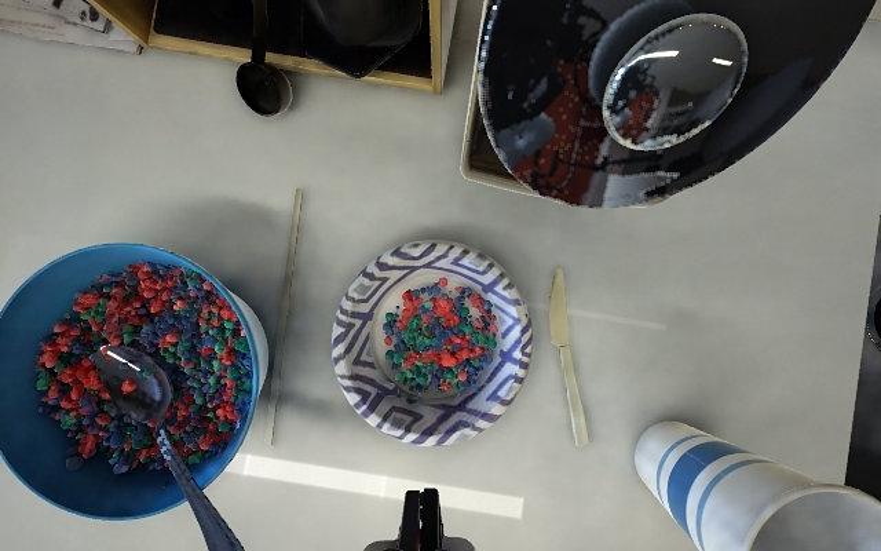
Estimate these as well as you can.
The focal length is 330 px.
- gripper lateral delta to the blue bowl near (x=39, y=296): 25.9 cm to the left
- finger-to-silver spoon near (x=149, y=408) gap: 22.6 cm
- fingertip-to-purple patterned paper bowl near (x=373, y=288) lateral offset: 4.3 cm to the left
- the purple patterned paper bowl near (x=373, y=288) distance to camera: 25.1 cm
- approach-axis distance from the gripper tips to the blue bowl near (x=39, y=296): 6.9 cm
